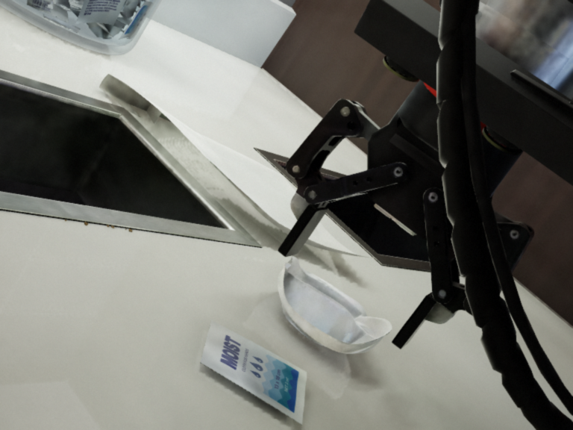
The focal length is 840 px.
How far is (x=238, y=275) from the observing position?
0.53 m

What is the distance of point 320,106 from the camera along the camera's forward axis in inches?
49.81

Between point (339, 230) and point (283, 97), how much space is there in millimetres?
491

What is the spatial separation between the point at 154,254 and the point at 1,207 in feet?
0.32

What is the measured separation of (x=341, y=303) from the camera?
577 millimetres

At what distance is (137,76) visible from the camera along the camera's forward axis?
82.1 cm

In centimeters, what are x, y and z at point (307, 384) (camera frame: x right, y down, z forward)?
(1.1, 9.2, 45.6)

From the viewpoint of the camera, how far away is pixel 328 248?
25.79 inches

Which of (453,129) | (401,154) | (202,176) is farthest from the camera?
(202,176)

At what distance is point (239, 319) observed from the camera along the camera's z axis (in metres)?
0.48

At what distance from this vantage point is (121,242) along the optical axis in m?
0.47

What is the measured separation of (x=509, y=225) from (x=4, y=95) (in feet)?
1.17

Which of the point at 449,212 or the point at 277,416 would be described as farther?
the point at 277,416

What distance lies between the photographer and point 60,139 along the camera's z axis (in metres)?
0.65

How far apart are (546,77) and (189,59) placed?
2.198ft

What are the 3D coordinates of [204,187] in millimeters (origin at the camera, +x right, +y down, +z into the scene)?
(-63, -21, 645)

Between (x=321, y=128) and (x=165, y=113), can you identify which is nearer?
(x=321, y=128)
